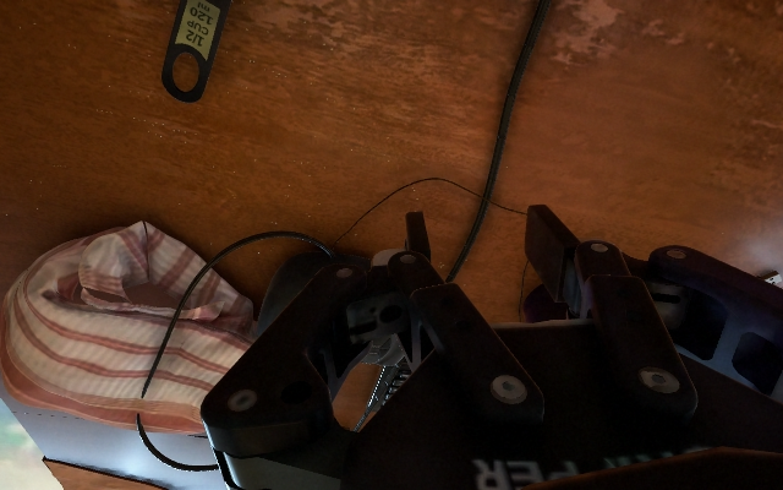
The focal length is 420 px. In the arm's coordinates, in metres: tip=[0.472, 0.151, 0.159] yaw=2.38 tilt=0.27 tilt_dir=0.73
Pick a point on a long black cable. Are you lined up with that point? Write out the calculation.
Long black cable: pixel (491, 181)
Where the gripper would land: (443, 100)
Error right in the image ≈ 0.034 m
Error up in the image ≈ -0.059 m
Image right, in the arm's axes = (cos(yaw), sin(yaw)) = (cos(2.38), sin(2.38)) = (-0.724, 0.690)
Image up, in the arm's axes = (-sin(yaw), cos(yaw)) = (-0.690, -0.724)
Move = error right × image right + error up × image up = 0.034 × (-0.724, 0.690) + (-0.059) × (-0.690, -0.724) = (0.016, 0.066) m
New position = tip + move = (0.472, 0.151) + (0.016, 0.066) = (0.488, 0.217) m
Distance to move = √(0.016² + 0.066²) = 0.068 m
Lined up (within 0.02 m)? 0.068 ≥ 0.02, so no
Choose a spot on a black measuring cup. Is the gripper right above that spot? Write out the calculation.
Black measuring cup: pixel (197, 27)
Where the gripper would land: (443, 100)
Error right in the image ≈ -0.120 m
Error up in the image ≈ 0.058 m
Image right, in the arm's axes = (cos(yaw), sin(yaw)) = (cos(2.38), sin(2.38)) = (-0.724, 0.690)
Image up, in the arm's axes = (-sin(yaw), cos(yaw)) = (-0.690, -0.724)
Move = error right × image right + error up × image up = -0.120 × (-0.724, 0.690) + 0.058 × (-0.690, -0.724) = (0.047, -0.125) m
New position = tip + move = (0.472, 0.151) + (0.047, -0.125) = (0.519, 0.026) m
Distance to move = √(0.047² + (-0.125)²) = 0.134 m
Lined up (within 0.02 m)? 0.134 ≥ 0.02, so no
